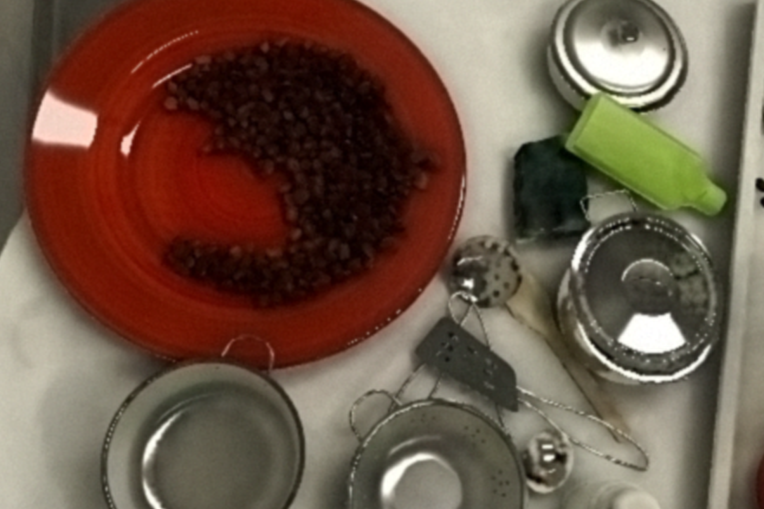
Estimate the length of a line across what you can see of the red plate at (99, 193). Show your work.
Real span ≈ 25.9 cm
Edges: (24, 149), (465, 188)
Span in pixels = √((465 − 24)² + (188 − 149)²) = 443 px
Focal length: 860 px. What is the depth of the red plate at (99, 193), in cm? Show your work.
Depth = focal length × real span / span in pixels = 860 × 25.9 / 443 = 50.3 cm
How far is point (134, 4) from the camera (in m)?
0.538
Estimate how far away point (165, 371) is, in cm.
42.6
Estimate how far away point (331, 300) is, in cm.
50.7
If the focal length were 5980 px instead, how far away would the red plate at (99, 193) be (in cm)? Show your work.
Depth = focal length × real span / span in pixels = 5980 × 25.9 / 443 = 349.6 cm
